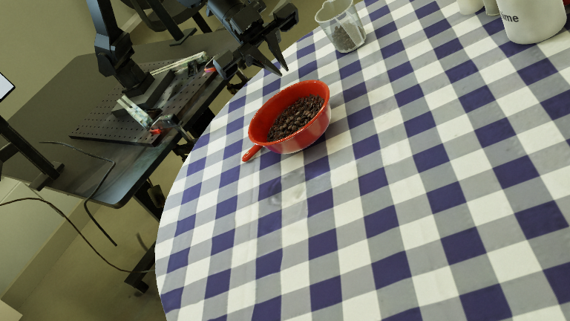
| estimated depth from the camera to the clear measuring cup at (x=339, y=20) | 1004mm |
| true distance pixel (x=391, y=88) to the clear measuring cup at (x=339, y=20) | 199mm |
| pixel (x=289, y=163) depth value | 894mm |
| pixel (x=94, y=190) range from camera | 1126mm |
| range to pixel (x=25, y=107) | 1999mm |
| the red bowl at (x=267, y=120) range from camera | 966mm |
